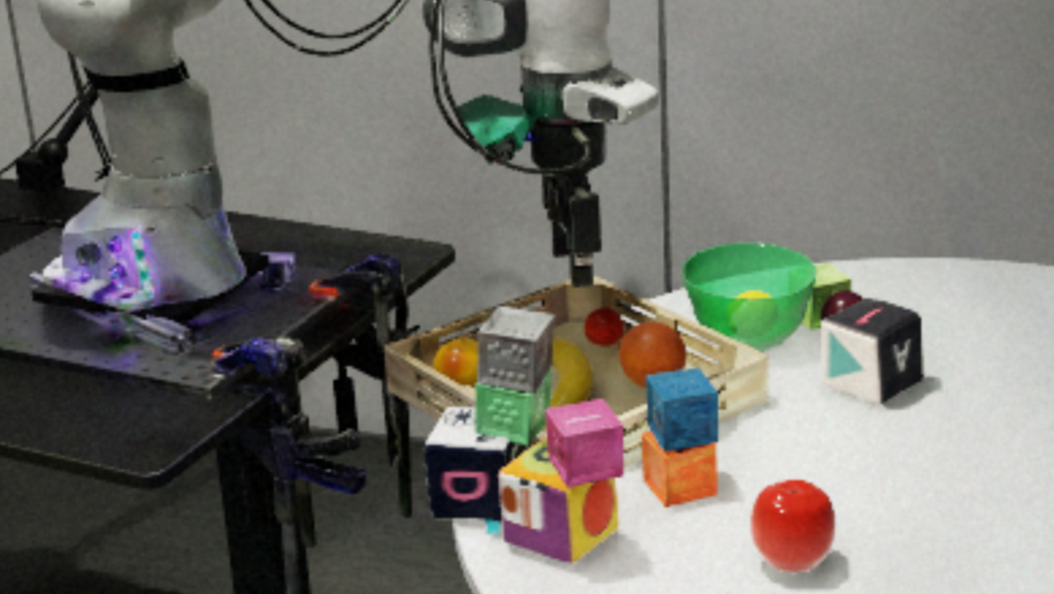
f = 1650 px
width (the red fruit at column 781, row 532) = 0.07 metres
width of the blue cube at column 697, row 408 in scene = 0.07 metres
